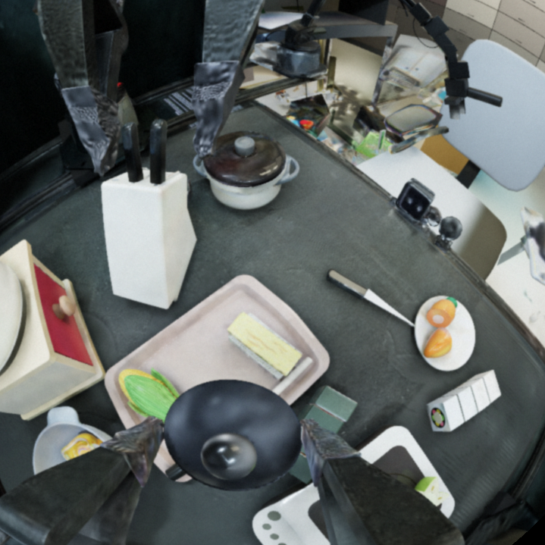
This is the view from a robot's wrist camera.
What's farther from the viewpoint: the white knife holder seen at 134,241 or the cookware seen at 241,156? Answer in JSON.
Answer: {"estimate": "cookware"}
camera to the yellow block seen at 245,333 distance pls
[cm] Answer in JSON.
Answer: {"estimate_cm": 27.2}
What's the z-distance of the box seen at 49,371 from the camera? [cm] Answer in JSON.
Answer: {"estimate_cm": 19.2}
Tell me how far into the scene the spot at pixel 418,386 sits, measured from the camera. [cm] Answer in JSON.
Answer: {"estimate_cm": 28.5}
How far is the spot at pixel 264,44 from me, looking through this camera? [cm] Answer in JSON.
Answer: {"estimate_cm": 60.0}
